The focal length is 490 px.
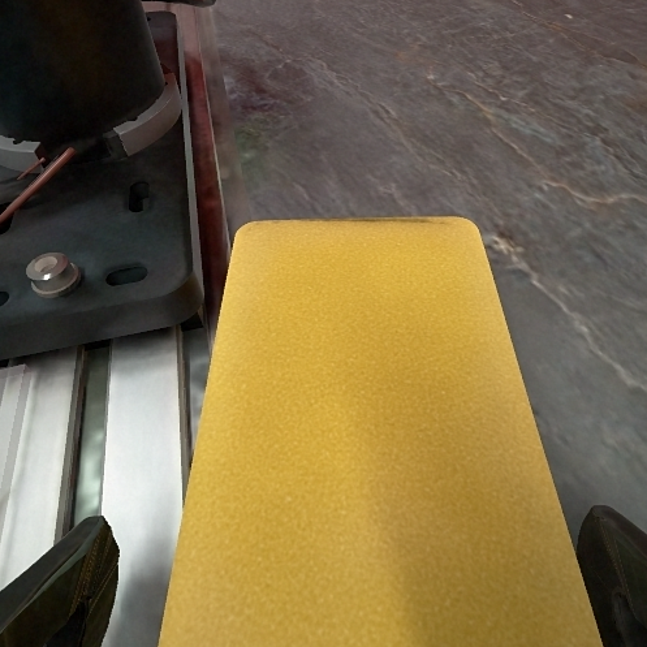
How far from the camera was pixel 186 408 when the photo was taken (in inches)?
5.59

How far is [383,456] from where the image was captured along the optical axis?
9.7cm

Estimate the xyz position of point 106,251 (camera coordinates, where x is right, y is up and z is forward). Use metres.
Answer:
(-0.062, 0.021, 0.140)

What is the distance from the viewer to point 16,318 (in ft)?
0.415

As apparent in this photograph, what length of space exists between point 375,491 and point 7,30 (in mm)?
153

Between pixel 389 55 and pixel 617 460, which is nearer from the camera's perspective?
pixel 617 460

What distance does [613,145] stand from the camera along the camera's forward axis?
202 millimetres

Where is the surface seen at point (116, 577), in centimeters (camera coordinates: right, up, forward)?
(-4.1, -5.1, 10.2)

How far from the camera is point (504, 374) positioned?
4.19 inches

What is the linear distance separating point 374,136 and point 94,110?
0.114 m

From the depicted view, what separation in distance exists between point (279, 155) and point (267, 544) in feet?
0.537

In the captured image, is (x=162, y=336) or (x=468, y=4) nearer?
(x=162, y=336)

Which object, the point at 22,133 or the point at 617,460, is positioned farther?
the point at 22,133

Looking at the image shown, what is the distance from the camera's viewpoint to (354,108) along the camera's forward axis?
9.01 inches

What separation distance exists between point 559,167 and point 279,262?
135mm

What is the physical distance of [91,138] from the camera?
0.530 feet

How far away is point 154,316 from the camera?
0.134 m

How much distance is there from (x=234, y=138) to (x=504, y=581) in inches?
8.11

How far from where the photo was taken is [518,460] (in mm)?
95

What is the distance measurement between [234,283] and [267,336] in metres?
0.020

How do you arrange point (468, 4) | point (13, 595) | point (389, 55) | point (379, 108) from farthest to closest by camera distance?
1. point (468, 4)
2. point (389, 55)
3. point (379, 108)
4. point (13, 595)

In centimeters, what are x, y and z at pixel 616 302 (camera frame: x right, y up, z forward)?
(9.3, 0.7, 15.1)

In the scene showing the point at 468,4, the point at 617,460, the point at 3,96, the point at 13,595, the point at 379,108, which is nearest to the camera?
the point at 13,595
